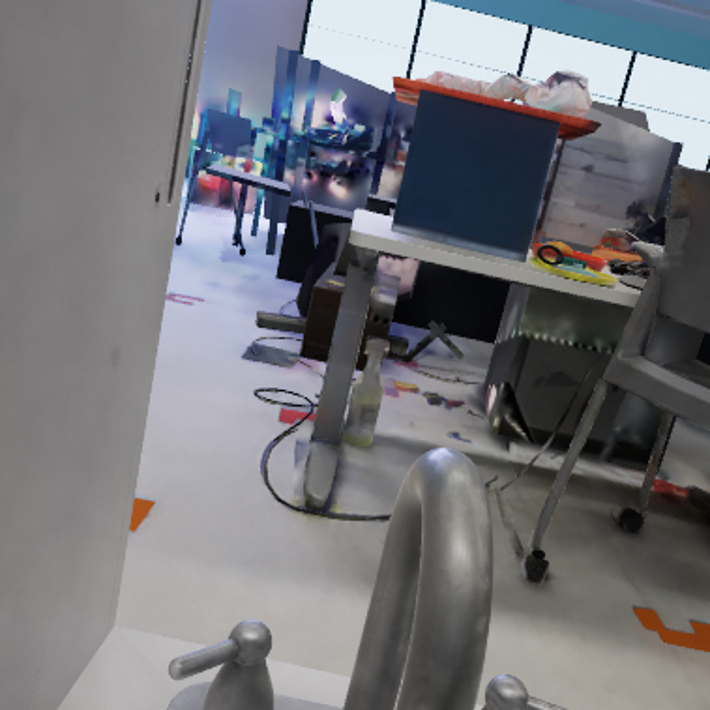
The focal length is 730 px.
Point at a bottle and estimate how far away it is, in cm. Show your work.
Location: (366, 411)
Edge pixels: (356, 445), (378, 338)
Size in the image = √((378 - 356)² + (445 - 338)²) = 109 px
Actual size ≈ 28.2 cm
Depth = focal length × actual size / size in the image = 730 × 28.2 / 109 = 188.9 cm
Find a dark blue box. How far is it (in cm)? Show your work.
Location: (473, 150)
Edge pixels: (457, 247), (490, 105)
Size in the image = √((490 - 457)² + (247 - 105)²) = 146 px
Actual size ≈ 26.8 cm
Depth = focal length × actual size / size in the image = 730 × 26.8 / 146 = 134.0 cm
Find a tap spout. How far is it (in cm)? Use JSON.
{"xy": [405, 636], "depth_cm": 26.6}
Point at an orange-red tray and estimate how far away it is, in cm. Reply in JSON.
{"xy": [401, 88], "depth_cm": 142.1}
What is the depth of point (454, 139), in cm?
137.4
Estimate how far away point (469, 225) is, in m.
1.411
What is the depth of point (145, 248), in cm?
27.8
